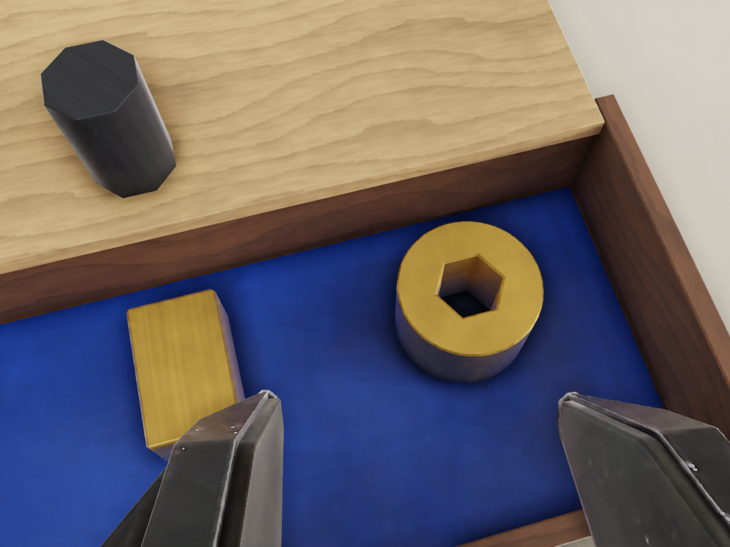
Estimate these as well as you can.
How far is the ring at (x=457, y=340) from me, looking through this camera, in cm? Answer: about 13 cm
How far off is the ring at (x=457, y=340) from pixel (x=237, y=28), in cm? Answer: about 7 cm
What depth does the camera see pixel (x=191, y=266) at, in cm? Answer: about 15 cm
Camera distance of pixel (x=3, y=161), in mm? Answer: about 136 mm
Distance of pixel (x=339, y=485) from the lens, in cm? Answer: about 14 cm
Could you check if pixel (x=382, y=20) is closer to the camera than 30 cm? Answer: yes
